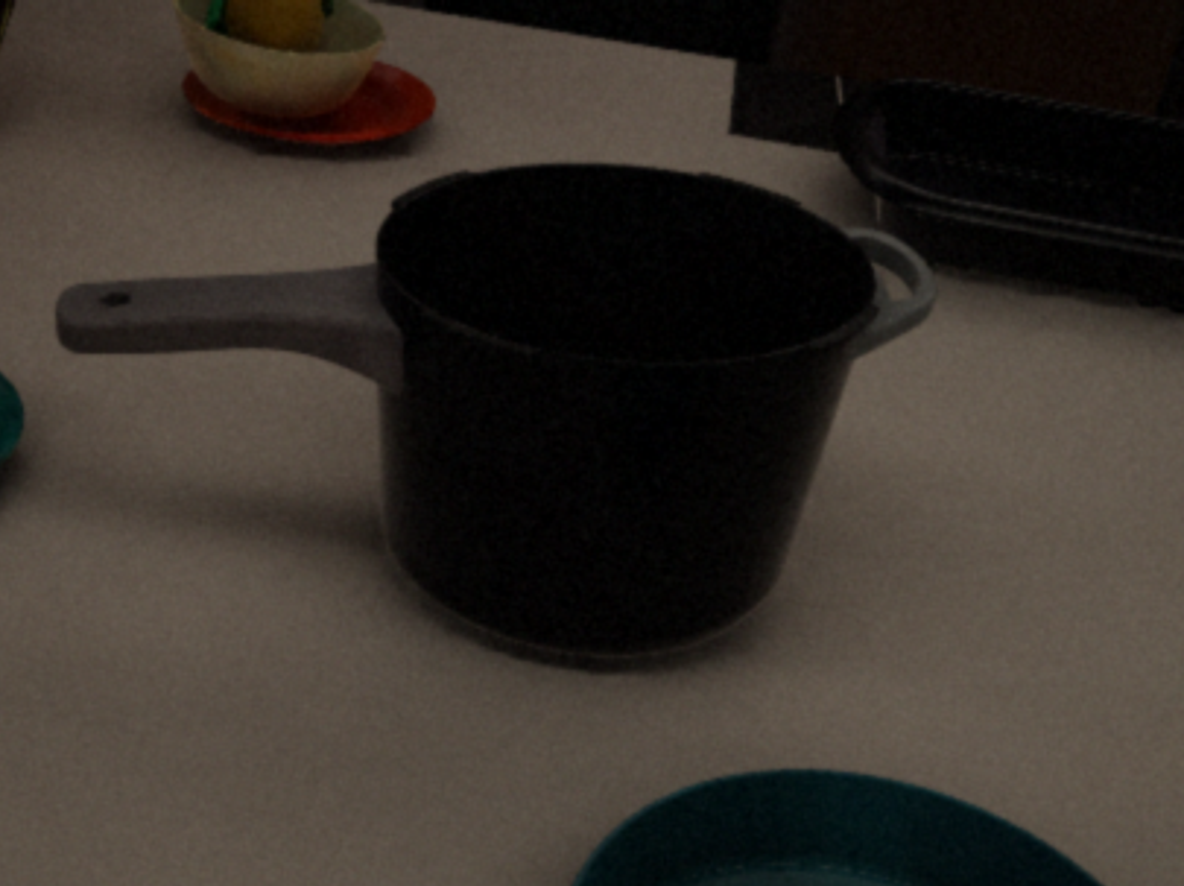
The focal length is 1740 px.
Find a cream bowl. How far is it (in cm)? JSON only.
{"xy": [276, 83], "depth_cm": 65.4}
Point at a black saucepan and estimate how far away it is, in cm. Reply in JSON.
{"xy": [647, 460], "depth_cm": 37.7}
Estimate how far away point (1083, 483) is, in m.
0.53
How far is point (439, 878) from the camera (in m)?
0.35
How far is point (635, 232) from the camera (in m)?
0.46
